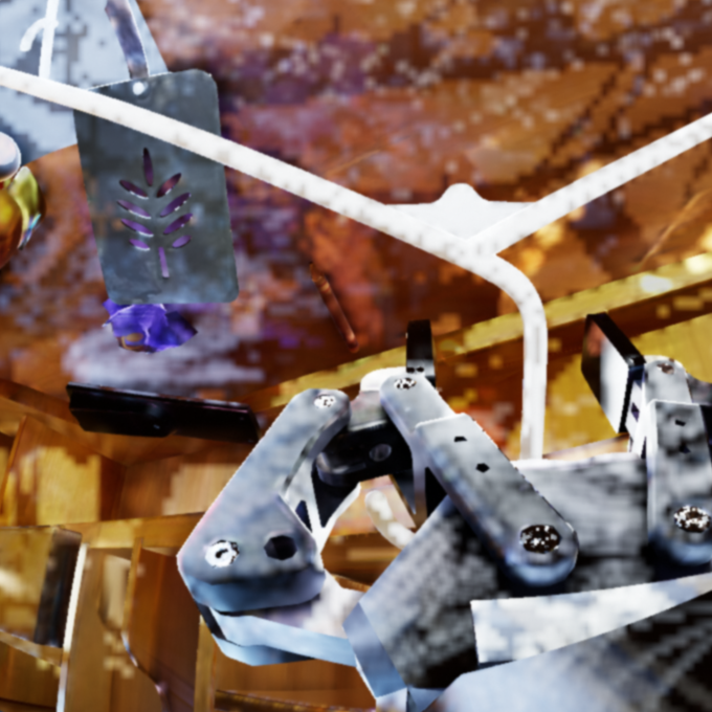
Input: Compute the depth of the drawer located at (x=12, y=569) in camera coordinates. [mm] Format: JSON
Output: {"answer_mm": 281}
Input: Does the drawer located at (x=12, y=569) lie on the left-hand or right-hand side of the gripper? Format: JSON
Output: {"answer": "left"}
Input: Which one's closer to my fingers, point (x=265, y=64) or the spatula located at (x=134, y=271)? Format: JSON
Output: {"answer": "point (x=265, y=64)"}
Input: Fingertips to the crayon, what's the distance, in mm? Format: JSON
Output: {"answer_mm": 194}
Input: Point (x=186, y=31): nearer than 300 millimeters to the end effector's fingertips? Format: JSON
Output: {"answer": true}
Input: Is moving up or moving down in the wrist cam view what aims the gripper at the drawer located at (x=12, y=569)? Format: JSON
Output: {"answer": "down"}
